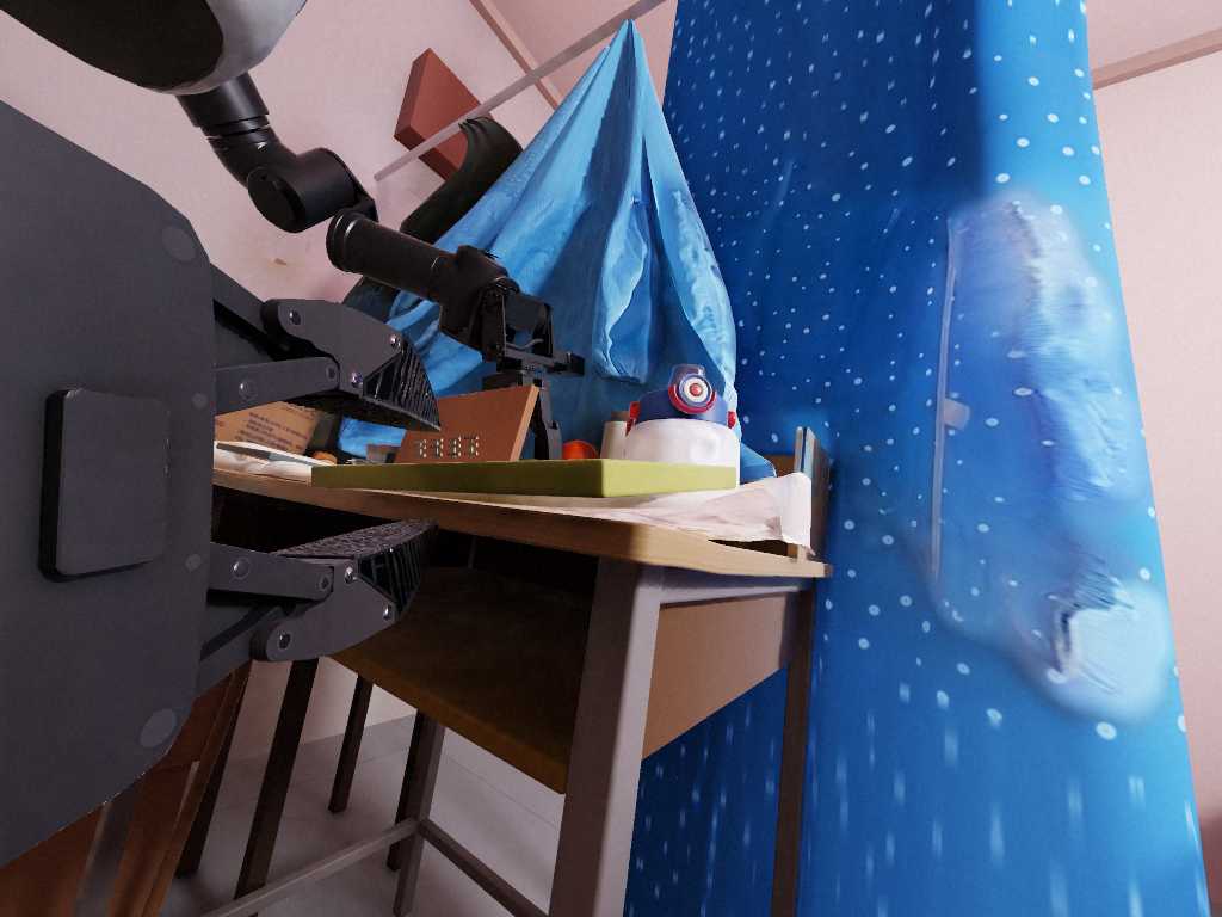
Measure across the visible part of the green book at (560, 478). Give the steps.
Physical size ≈ 22.8 cm
Edge pixels: (311, 478), (736, 478)
Apparent size = 736 - 311 = 425 px
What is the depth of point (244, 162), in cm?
55.1
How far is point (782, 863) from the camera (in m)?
0.506
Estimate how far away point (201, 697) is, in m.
0.653
